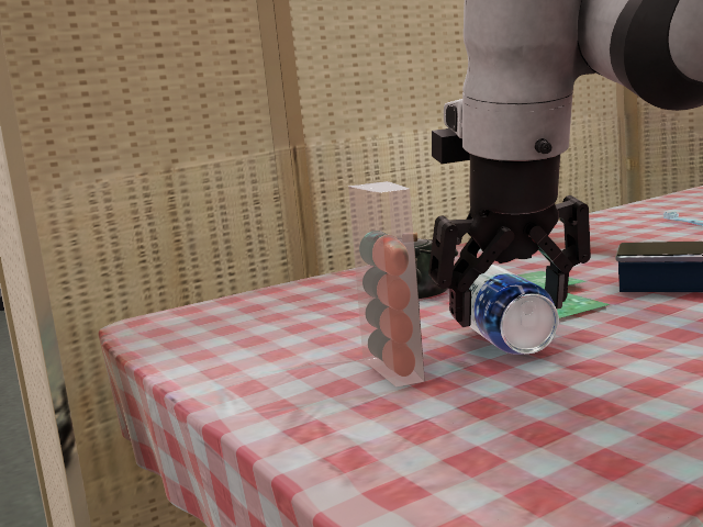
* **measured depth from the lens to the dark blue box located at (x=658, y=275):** 83cm
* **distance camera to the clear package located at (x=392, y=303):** 62cm
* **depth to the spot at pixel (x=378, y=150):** 147cm
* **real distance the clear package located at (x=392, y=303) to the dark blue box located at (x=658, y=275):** 37cm
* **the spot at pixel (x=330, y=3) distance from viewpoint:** 137cm
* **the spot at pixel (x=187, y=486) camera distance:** 71cm
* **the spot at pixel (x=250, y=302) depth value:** 97cm
